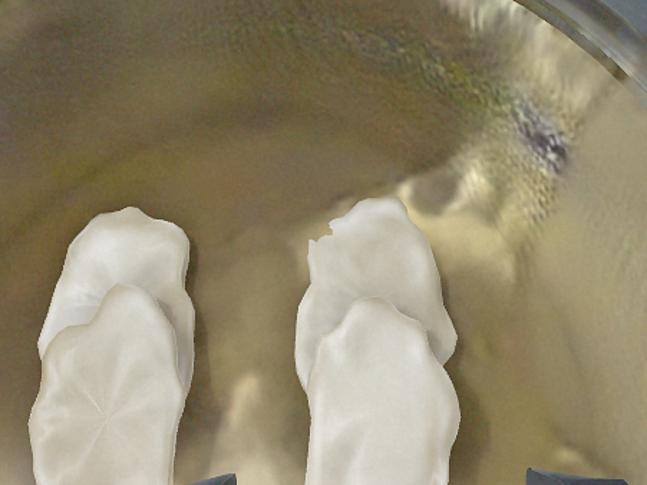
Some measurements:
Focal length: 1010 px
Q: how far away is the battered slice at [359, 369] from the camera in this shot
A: Estimated at 0.316 meters.
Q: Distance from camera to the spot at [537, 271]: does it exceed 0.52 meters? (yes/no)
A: no
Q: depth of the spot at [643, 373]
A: Maybe 0.302 meters.
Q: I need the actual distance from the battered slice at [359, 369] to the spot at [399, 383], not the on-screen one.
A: The distance is about 0.013 meters.
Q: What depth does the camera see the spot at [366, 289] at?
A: It's 0.336 meters away.
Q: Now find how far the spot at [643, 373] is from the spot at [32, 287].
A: Roughly 0.202 meters in a straight line.
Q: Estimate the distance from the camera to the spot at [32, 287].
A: It's 0.348 meters away.
